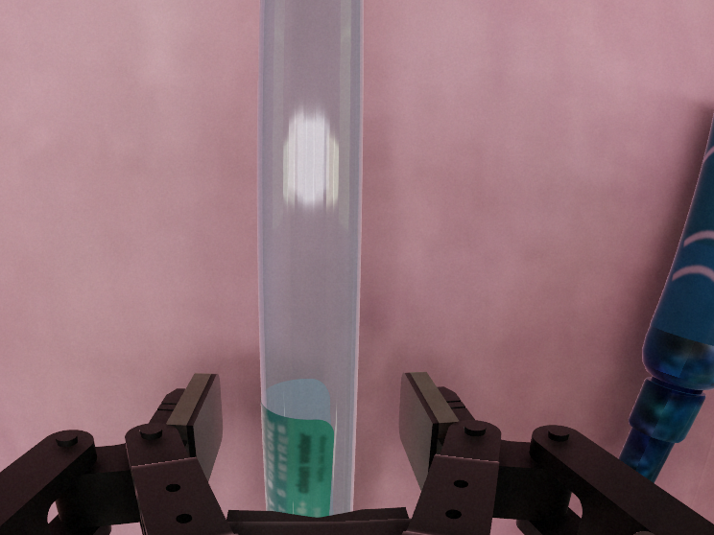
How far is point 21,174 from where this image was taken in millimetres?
148

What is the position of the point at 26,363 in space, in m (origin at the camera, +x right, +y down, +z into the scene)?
(-0.117, 0.034, 0.159)

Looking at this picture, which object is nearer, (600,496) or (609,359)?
(600,496)

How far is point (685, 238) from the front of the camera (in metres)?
0.161

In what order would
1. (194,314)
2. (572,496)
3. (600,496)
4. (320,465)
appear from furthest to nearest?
(572,496)
(194,314)
(320,465)
(600,496)

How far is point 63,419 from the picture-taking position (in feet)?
0.538

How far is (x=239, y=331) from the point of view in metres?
0.165

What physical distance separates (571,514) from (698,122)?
15.4cm

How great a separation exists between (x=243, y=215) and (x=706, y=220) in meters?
0.155

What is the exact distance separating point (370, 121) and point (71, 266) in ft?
0.354

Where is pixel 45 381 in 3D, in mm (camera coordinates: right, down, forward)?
(-110, 41, 161)

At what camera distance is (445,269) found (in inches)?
6.65

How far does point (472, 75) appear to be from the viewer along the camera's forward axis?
15.9cm

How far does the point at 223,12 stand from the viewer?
0.147m

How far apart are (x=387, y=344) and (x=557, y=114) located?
0.096 metres

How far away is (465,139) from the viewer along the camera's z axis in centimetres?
16.2

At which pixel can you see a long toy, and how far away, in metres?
[293,120], 0.124 metres

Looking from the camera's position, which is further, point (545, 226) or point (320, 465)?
point (545, 226)
